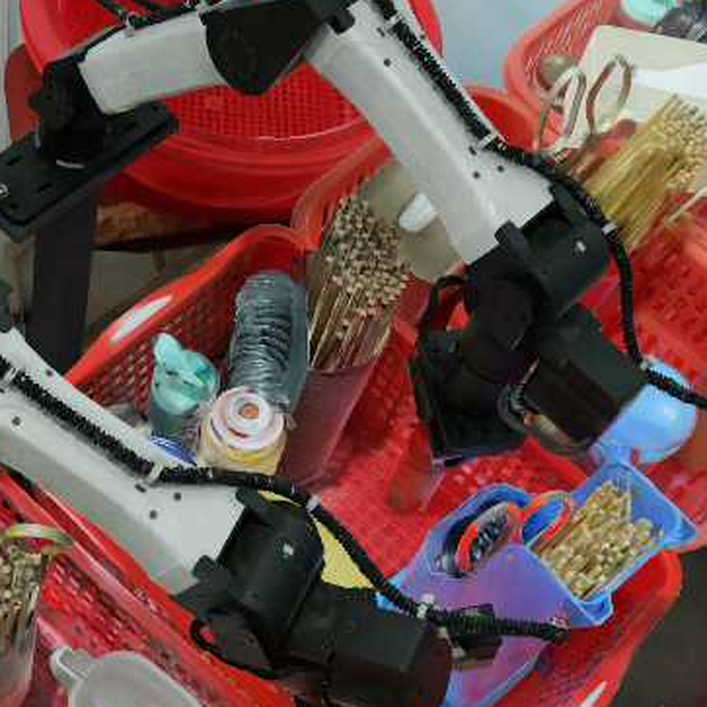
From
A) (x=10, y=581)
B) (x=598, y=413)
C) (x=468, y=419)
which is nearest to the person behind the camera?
(x=10, y=581)

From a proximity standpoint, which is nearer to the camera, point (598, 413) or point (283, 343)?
point (598, 413)

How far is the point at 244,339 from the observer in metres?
1.107

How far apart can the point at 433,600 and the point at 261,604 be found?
10.9 cm

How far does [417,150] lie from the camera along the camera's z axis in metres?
0.930

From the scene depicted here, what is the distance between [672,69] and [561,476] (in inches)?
16.49

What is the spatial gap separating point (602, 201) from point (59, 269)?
0.535 m

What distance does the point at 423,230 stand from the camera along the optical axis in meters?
1.286

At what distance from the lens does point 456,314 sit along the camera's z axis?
1.232 meters

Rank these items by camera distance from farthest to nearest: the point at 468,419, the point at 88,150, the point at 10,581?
the point at 88,150 > the point at 468,419 > the point at 10,581

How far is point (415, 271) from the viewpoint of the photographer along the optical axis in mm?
1266

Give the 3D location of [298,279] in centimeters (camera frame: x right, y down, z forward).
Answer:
(-4.4, -6.0, 113.5)

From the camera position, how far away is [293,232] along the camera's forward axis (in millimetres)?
1222

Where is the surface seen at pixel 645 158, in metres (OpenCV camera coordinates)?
(0.241, -0.161, 1.198)

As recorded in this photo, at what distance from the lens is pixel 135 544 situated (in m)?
0.786

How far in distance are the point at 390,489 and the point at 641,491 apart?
0.290 meters

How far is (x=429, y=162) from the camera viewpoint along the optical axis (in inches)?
36.56

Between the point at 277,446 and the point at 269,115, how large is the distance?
733 millimetres

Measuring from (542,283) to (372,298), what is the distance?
15.9 centimetres

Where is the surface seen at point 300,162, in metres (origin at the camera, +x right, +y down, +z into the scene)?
(-0.056, -0.200, 1.486)

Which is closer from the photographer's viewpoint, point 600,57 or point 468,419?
point 468,419

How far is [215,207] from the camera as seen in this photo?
5.329 feet

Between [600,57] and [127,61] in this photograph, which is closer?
[127,61]
